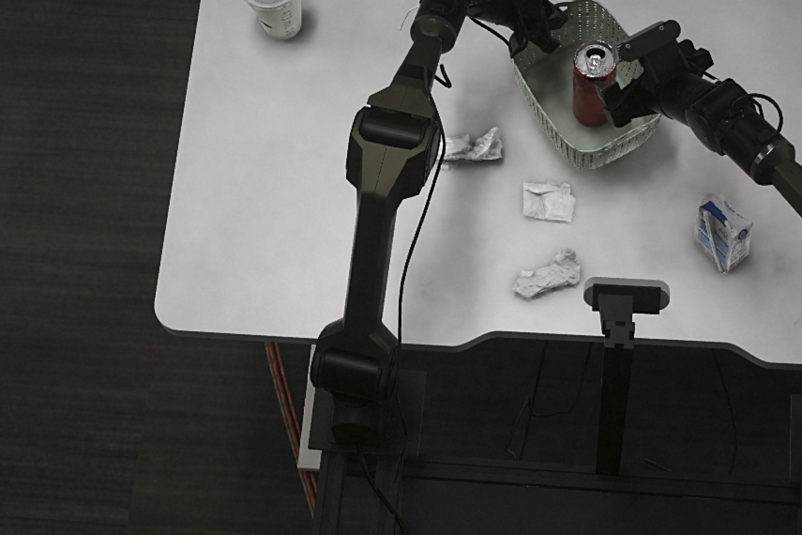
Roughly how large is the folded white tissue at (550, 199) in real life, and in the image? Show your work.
Physical span ≈ 7.0 cm
Opposite edges: (523, 196), (574, 203)
Span in pixels = √((574 - 523)² + (203 - 196)²) = 51 px
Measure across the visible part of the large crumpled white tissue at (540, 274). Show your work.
Physical span ≈ 9.2 cm
Opposite edges: (512, 283), (578, 263)
Span in pixels = √((578 - 512)² + (283 - 263)²) = 69 px
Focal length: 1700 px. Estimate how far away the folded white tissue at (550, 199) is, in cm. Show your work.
Distance = focal length · physical span / span in pixels = 1700 · 7.0 / 51 = 233.3 cm
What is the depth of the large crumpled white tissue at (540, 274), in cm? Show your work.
Distance = focal length · physical span / span in pixels = 1700 · 9.2 / 69 = 226.7 cm
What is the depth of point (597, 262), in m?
2.269
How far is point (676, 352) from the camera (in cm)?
300.2
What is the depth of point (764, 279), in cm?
224.9
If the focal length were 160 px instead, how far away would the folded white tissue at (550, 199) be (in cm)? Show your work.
Distance = focal length · physical span / span in pixels = 160 · 7.0 / 51 = 22.0 cm
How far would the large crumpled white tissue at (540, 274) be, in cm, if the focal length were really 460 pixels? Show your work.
Distance = focal length · physical span / span in pixels = 460 · 9.2 / 69 = 61.3 cm
